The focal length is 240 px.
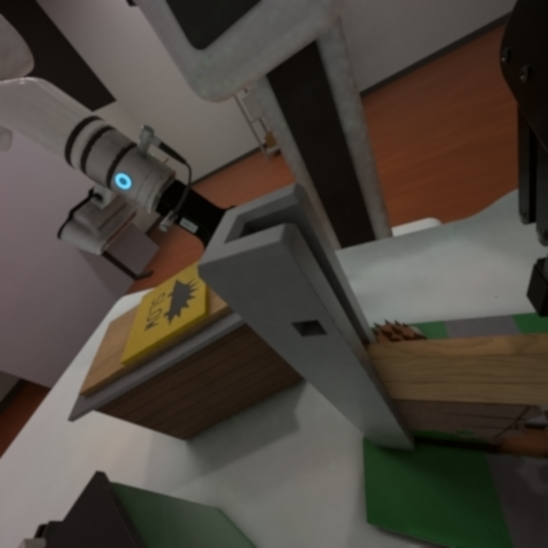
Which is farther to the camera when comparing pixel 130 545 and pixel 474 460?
pixel 474 460

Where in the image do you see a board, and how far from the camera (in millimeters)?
[104,362], 207 millimeters

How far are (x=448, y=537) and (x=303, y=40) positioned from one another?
1.372ft

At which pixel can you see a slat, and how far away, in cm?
(502, 396), 9.9 cm

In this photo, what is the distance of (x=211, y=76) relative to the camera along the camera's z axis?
0.917ft

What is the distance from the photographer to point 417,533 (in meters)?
0.140

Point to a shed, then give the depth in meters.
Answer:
(189, 398), 0.222 meters

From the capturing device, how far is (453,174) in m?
1.412

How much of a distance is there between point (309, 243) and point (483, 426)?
15.1 cm

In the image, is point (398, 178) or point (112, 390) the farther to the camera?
point (398, 178)

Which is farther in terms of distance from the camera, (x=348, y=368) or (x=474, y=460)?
(x=474, y=460)

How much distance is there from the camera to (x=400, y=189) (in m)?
1.557

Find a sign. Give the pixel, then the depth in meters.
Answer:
[149,324], 0.201 meters

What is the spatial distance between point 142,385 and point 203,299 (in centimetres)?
9.0

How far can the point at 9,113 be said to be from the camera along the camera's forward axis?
0.683 feet

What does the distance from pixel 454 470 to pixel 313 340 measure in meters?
0.161

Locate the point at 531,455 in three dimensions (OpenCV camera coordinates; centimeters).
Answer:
(15.1, 10.7, 14.2)

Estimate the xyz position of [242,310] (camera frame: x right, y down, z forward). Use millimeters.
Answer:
(-9, 10, 68)

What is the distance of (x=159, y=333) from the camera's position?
18.5 centimetres

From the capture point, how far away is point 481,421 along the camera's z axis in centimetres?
12.5

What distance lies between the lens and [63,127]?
217mm
